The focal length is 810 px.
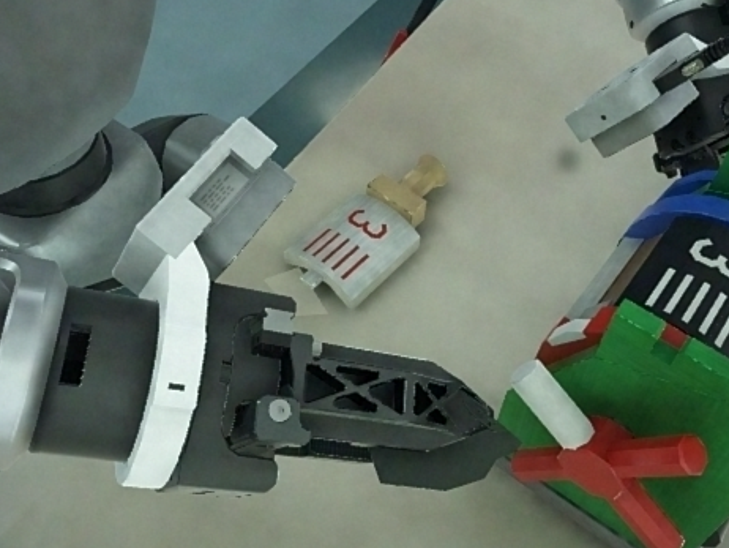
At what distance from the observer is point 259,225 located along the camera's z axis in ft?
0.853

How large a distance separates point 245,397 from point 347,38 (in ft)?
5.657

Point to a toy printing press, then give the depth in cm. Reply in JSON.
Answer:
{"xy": [696, 454], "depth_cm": 26.6}

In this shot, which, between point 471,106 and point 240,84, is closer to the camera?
point 471,106

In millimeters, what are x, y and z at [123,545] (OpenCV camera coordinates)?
(-105, 118, 366)

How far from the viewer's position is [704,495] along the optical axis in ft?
0.992

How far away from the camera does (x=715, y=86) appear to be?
1.276 ft

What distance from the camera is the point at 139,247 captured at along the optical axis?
24.9 cm

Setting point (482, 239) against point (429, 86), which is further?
point (429, 86)

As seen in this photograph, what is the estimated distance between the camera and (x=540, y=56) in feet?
1.930

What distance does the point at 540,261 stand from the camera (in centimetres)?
47.1

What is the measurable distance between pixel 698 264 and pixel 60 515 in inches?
11.58

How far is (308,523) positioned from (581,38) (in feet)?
1.367

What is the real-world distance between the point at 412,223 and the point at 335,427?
23.4 cm

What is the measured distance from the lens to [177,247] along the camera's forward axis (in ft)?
0.797

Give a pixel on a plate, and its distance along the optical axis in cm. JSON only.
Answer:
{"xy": [368, 225], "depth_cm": 45.8}

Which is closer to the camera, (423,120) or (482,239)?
(482,239)

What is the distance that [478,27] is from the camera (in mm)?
606

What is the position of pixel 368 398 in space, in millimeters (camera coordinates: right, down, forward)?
(1, 37, 246)
